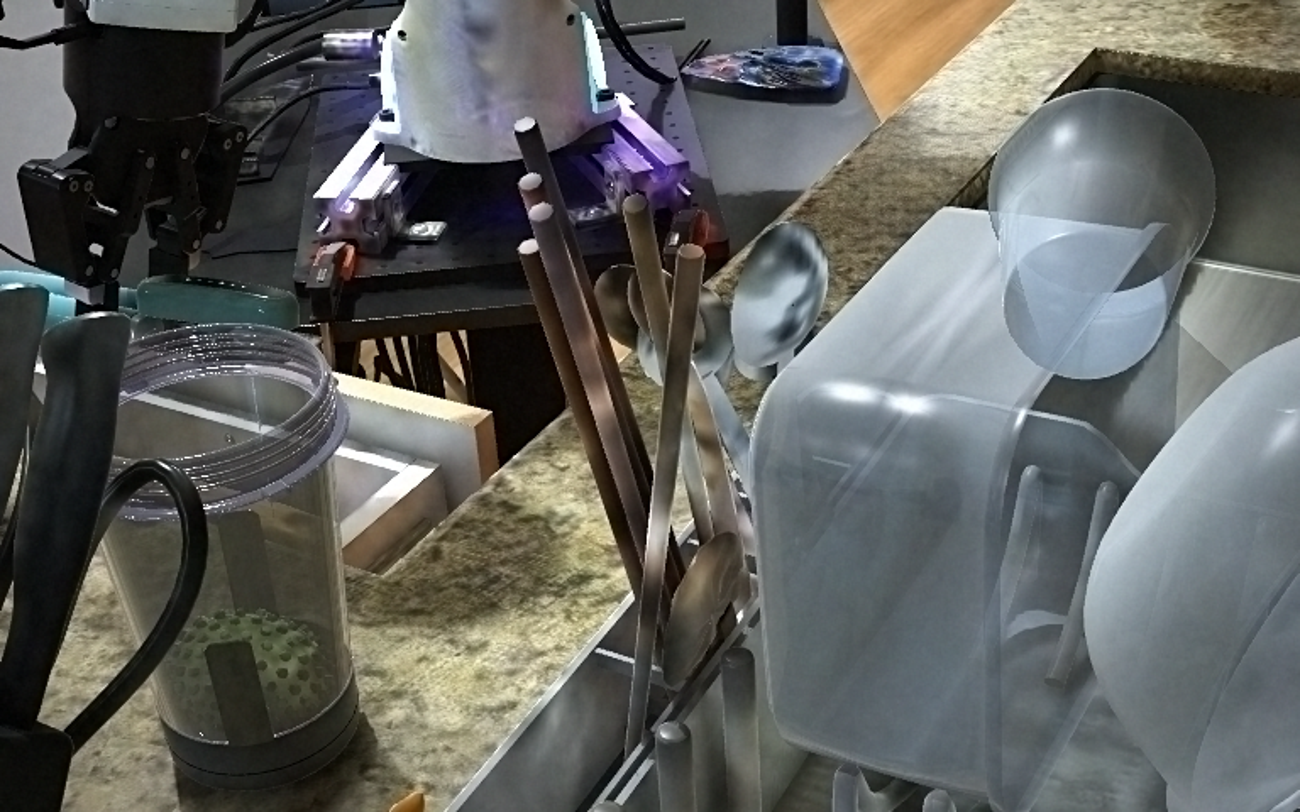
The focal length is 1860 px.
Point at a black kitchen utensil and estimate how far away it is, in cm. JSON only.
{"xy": [55, 543], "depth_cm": 48.5}
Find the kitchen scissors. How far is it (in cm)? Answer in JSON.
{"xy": [82, 726], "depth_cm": 52.4}
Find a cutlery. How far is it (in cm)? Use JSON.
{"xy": [791, 256], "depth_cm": 56.4}
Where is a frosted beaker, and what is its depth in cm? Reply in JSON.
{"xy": [1099, 188], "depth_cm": 54.0}
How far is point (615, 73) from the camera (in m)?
1.610
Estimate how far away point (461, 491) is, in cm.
103.7
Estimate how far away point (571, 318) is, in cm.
48.4
